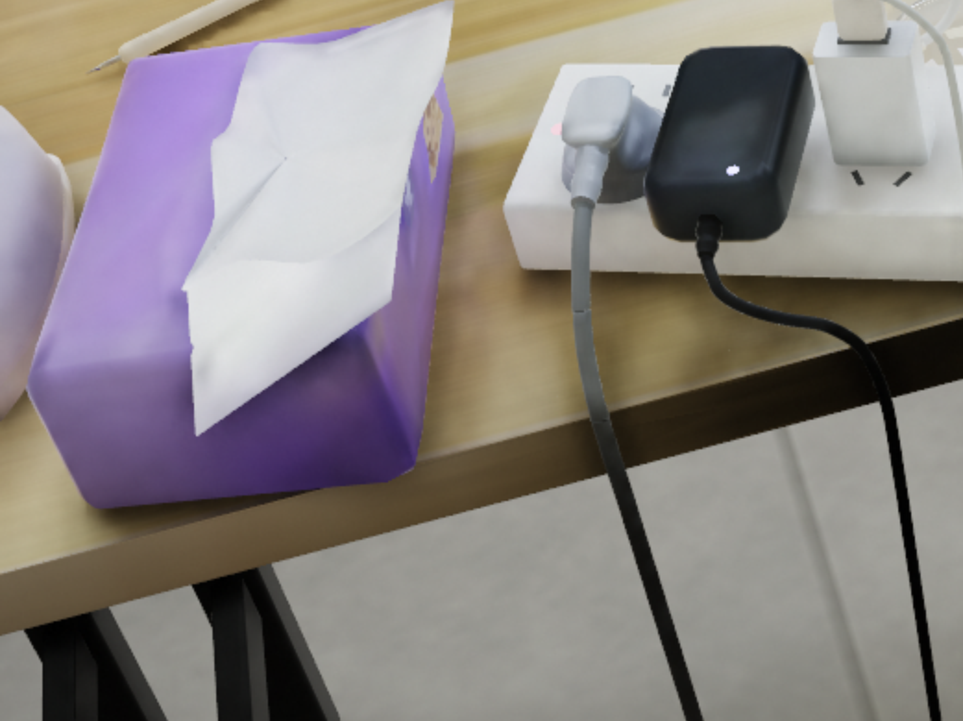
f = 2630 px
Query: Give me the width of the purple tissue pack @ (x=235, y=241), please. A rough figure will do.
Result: approximately 4 in
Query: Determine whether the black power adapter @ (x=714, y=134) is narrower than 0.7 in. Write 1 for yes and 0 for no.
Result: 0
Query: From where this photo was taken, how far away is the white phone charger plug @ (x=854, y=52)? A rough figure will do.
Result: approximately 30 in
